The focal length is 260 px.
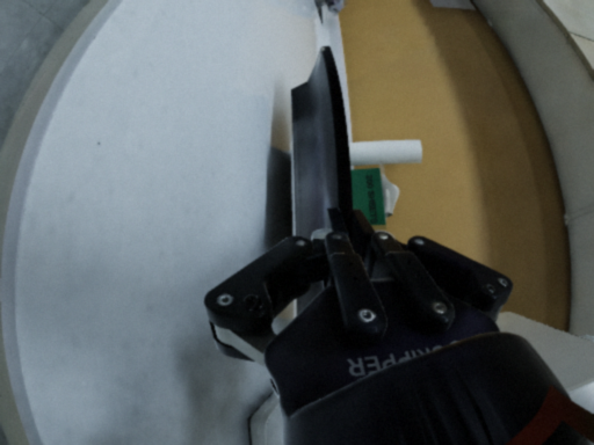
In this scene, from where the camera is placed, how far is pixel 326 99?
18.5 centimetres

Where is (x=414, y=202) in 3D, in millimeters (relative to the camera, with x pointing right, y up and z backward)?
(298, 51, -602)

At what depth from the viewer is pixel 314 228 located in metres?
0.21

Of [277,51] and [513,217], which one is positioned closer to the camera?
[277,51]

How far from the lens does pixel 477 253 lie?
52.6cm

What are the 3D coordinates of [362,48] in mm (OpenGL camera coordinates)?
(232, 619, -744)

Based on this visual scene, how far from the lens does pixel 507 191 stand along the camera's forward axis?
52.2 centimetres

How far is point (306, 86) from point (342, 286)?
0.23 m

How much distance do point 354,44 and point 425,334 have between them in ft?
3.22

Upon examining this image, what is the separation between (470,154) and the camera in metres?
0.57

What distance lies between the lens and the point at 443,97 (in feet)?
2.05

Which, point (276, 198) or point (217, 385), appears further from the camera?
point (276, 198)

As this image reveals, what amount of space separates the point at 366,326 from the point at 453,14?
4.037ft

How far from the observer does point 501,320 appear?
1.051ft

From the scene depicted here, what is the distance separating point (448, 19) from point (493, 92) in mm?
406

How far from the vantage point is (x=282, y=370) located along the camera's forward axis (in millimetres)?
60
